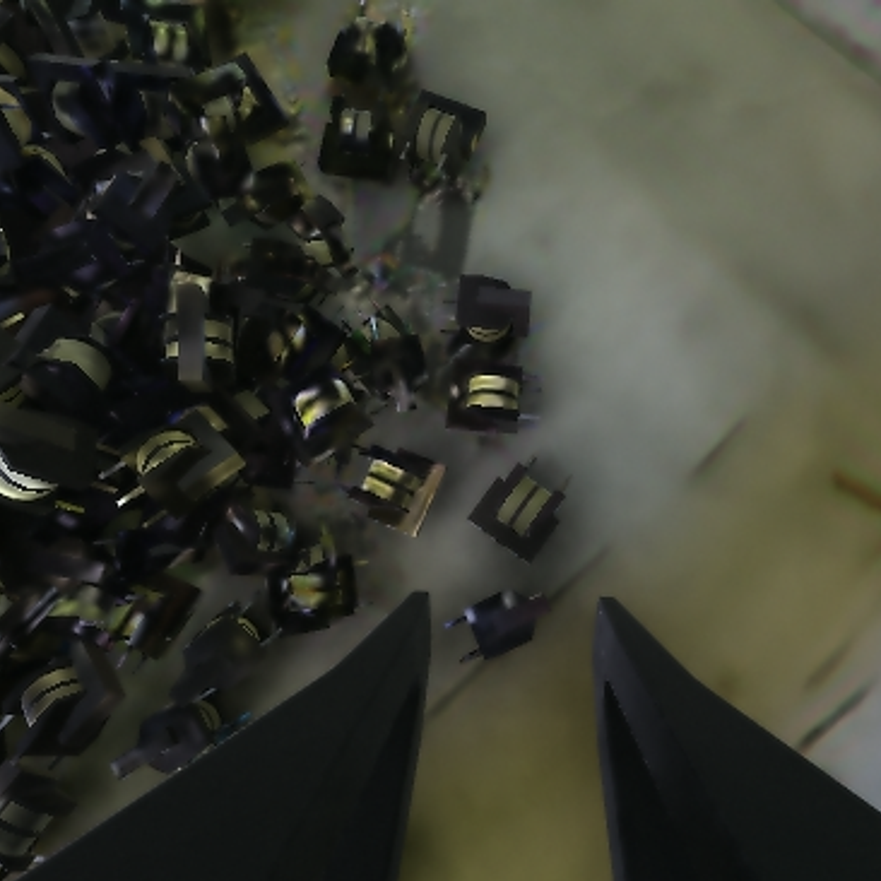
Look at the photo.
How much lateral travel brings the tool tip in line with the point at (34,321)? Give it in cm. left: 7.6 cm
Gripper needs to face the point at (10,297). What's the shift across and up/down? Give it in cm. left: 9.6 cm, up: 5.1 cm
Should the gripper go up or down in the onboard camera view so it's aimed squarely at the point at (34,321)? up
How much farther forward along the gripper's pointing direction is the point at (10,297) than the fingertips? Give it in cm. approx. 3.3 cm
How far back from the lens is the point at (34,321)? Give it in cm. approx. 9.9 cm
